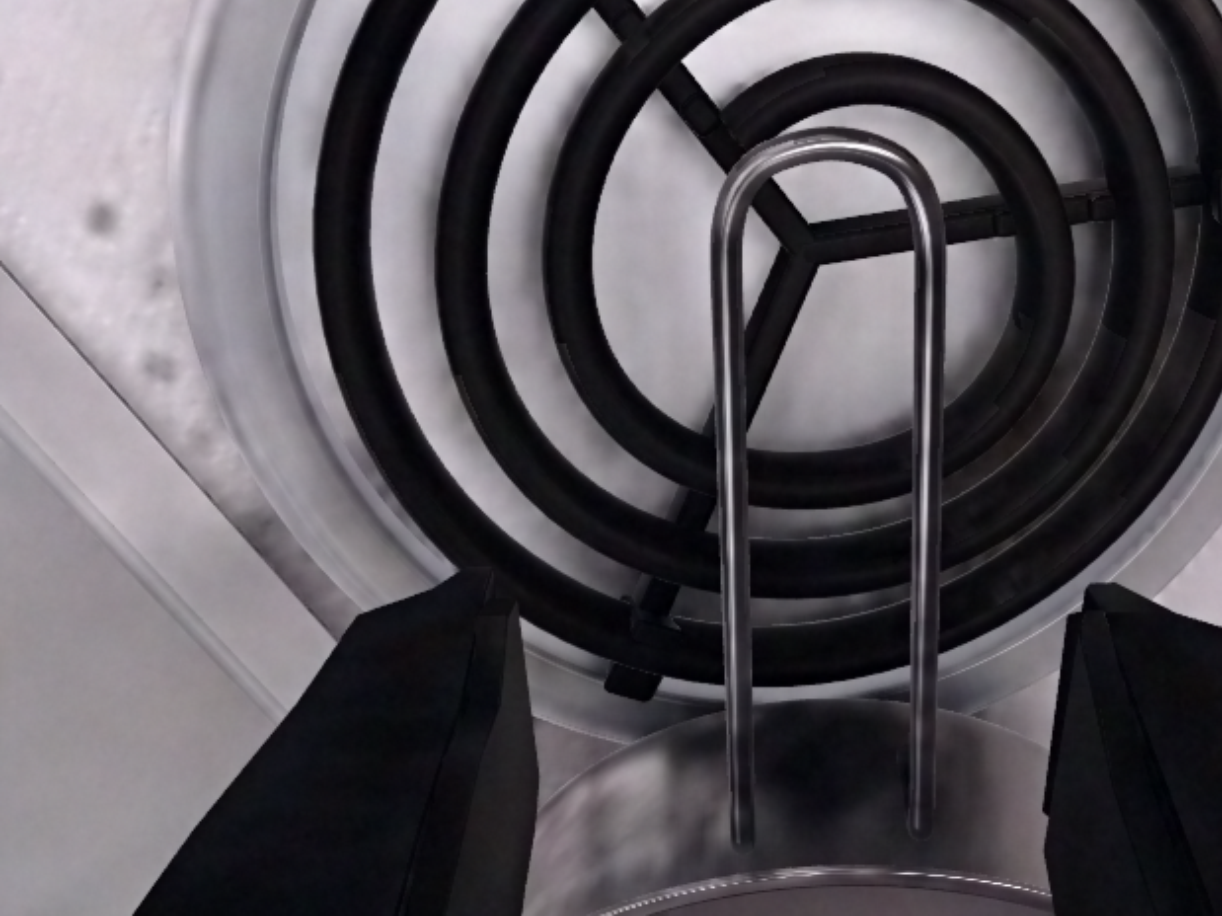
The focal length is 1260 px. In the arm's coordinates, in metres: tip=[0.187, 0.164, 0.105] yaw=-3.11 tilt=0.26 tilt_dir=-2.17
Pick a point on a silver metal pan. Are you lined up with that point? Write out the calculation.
Silver metal pan: pixel (705, 784)
Going straight down, the gripper lands at: (725, 483)
Error right in the picture ≈ -0.004 m
Error up in the picture ≈ -0.028 m
Picture right, in the arm's axes = (cos(yaw), sin(yaw)) = (cos(-3.11), sin(-3.11)) = (-1.000, -0.032)
Picture up, in the arm's axes = (-sin(yaw), cos(yaw)) = (0.032, -1.000)
Move = error right · picture right + error up · picture up = -0.004 · (-1.000, -0.032) + (-0.028) · (0.032, -1.000) = (0.003, 0.028) m
New position = tip + move = (0.187, 0.164) + (0.003, 0.028) = (0.190, 0.192) m
Length of the move = √(0.003² + 0.028²) = 0.028 m
Lined up (within 0.02 m)? 0.028 ≥ 0.02, so no
